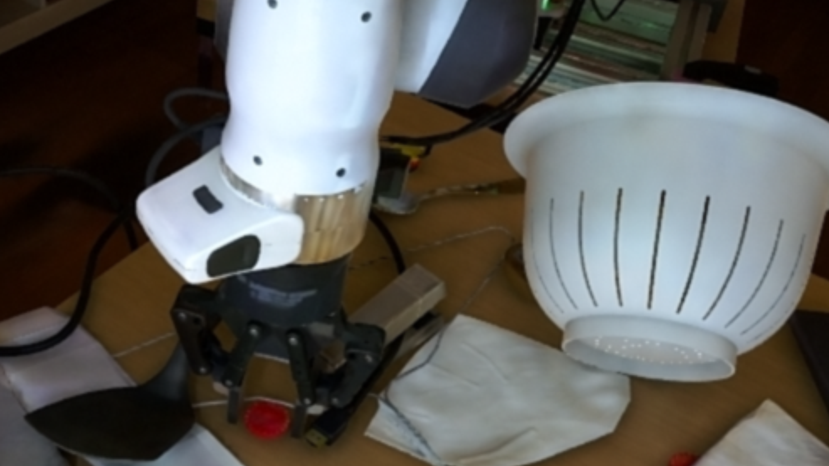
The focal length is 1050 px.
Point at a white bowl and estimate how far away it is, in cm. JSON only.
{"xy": [757, 162], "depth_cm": 69.9}
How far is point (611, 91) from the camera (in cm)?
71.6
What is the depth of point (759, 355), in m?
0.879
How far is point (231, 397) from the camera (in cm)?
71.1
